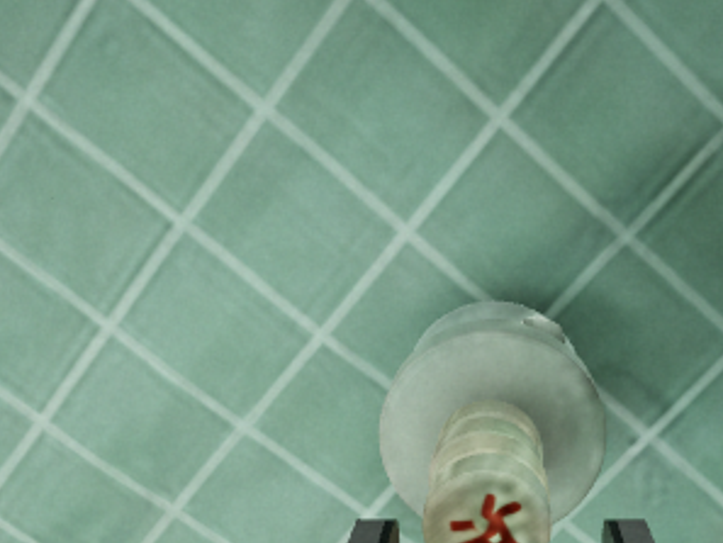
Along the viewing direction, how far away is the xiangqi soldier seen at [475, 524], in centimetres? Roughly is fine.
Maybe 14 cm.
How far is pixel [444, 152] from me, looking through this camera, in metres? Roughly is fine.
It's about 0.21 m away.
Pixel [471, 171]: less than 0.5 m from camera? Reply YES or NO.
YES
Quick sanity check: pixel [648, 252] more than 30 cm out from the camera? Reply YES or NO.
NO
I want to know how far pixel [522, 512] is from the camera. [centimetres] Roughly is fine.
Roughly 13 cm from the viewpoint.
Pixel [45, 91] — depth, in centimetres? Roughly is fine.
Approximately 23 cm.
